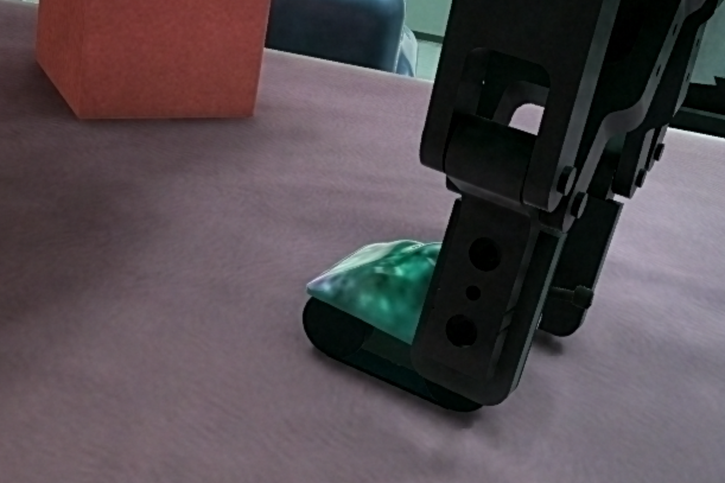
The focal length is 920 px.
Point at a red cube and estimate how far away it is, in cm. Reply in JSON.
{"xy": [115, 37], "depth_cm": 32.4}
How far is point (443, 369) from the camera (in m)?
0.19
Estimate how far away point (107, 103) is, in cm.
33.2
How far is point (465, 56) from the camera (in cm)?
15.3
